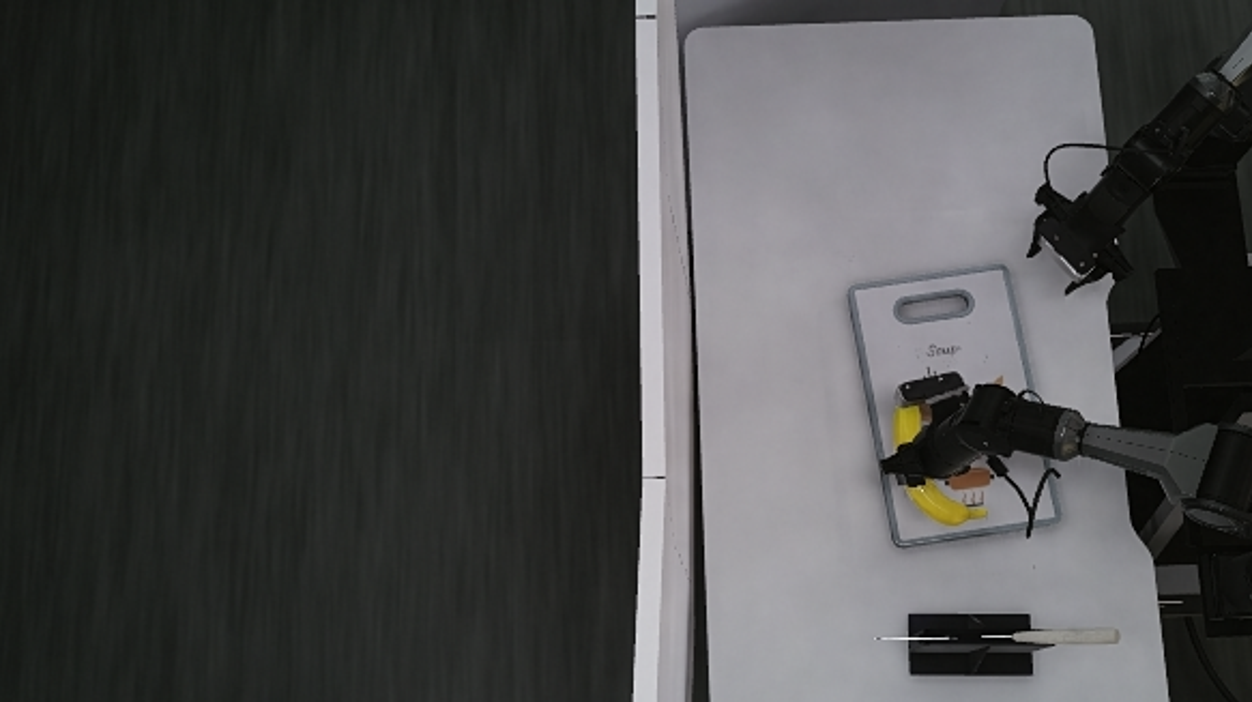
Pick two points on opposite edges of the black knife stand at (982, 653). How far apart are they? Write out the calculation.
Real size ≈ 8.0 cm
Edges: (982, 613), (982, 676)
Size in pixels = 676 - 613 = 63 px
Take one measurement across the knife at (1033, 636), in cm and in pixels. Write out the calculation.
Real size ≈ 16.0 cm
Edges: (984, 636), (1121, 636)
Size in pixels = 1121 - 984 = 137 px
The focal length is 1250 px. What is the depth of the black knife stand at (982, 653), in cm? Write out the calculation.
Depth = focal length · real size / size in pixels = 1250 · 8.0 / 63 = 158.7 cm
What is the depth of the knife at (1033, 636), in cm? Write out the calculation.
Depth = focal length · real size / size in pixels = 1250 · 16.0 / 137 = 146.0 cm
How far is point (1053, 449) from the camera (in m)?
1.324
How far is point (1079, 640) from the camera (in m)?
1.476
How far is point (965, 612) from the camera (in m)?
1.632
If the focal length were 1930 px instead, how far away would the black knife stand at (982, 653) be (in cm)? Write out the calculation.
Depth = focal length · real size / size in pixels = 1930 · 8.0 / 63 = 245.1 cm
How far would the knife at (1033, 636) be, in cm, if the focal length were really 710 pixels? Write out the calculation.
Depth = focal length · real size / size in pixels = 710 · 16.0 / 137 = 82.9 cm
